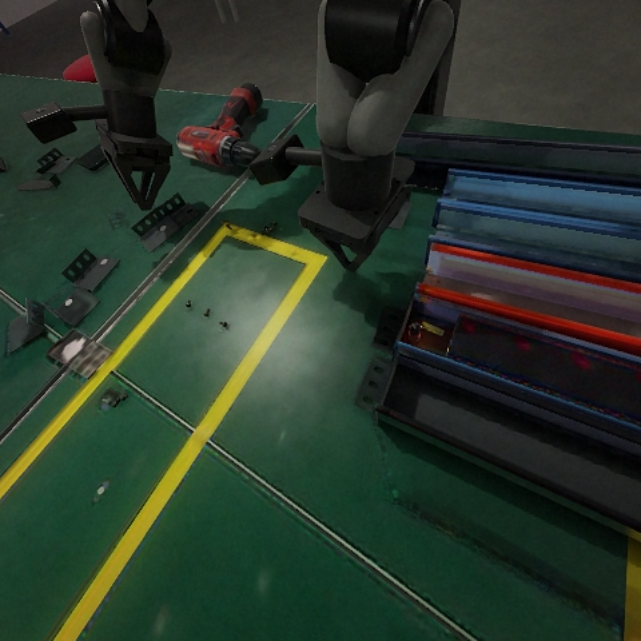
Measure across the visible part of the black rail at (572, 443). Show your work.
True size ≈ 6.6 cm
Opposite edges: (548, 497), (586, 415)
Size in pixels = √((586 - 548)² + (497 - 415)²) = 90 px
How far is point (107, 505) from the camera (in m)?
0.30
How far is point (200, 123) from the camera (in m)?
0.64
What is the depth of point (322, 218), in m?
0.25
